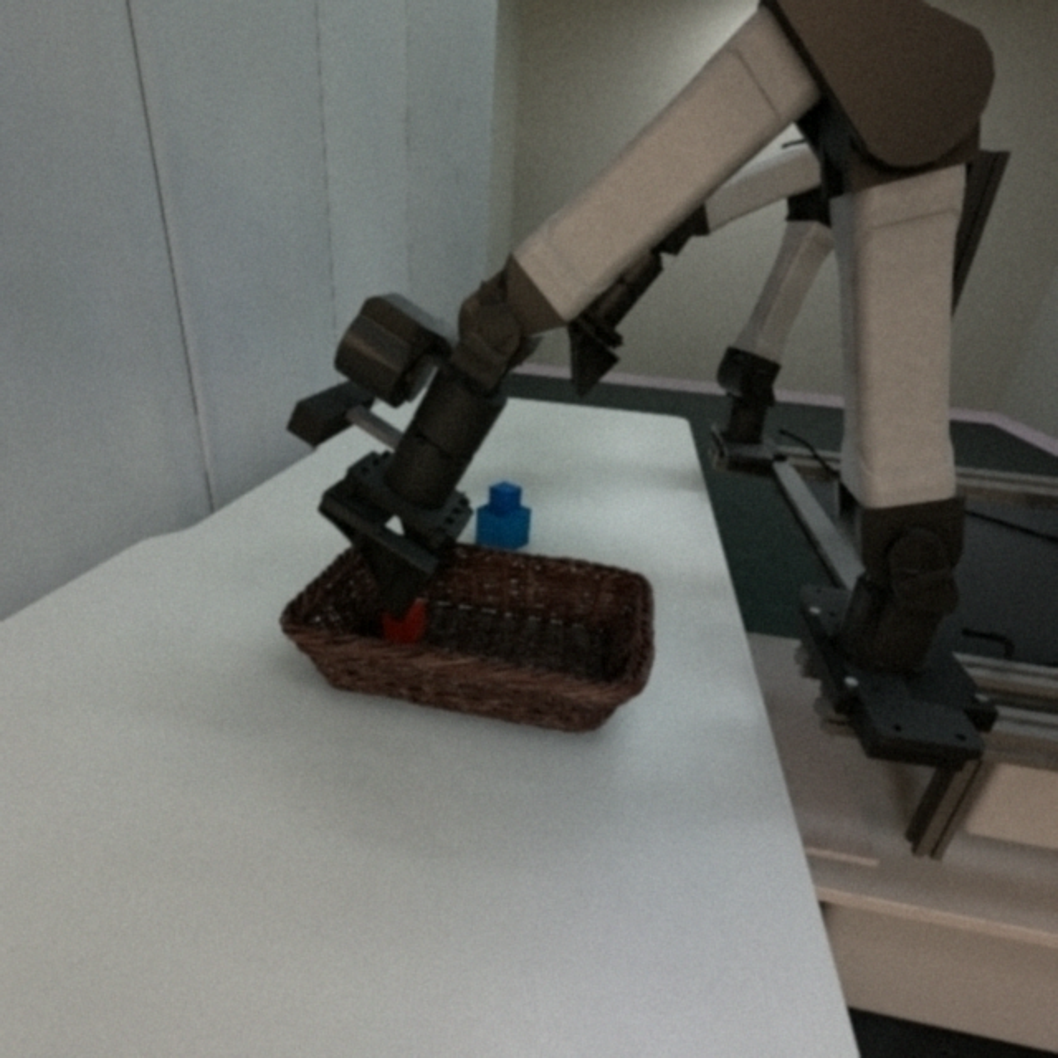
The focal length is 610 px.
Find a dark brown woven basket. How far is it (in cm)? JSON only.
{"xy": [440, 658], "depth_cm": 44.6}
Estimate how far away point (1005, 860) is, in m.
0.723
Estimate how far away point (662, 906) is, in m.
0.364
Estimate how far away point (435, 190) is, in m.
1.550
